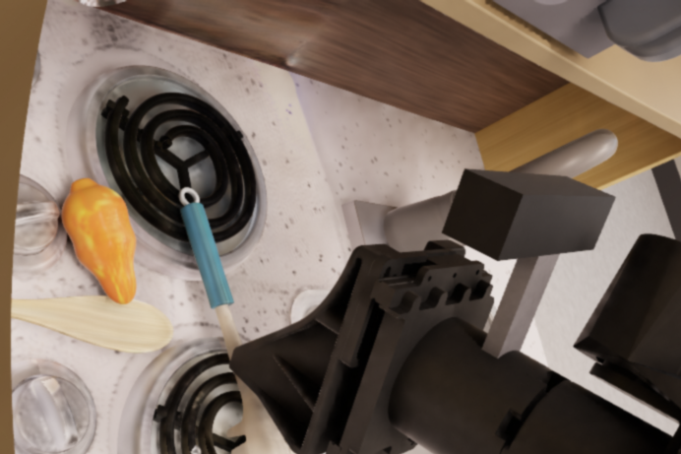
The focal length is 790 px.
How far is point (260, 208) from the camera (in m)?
0.498
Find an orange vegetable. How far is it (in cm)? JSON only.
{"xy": [88, 201], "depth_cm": 38.2}
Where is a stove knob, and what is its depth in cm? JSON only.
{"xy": [45, 433], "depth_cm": 34.6}
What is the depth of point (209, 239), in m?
0.432
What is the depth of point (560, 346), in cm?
217.7
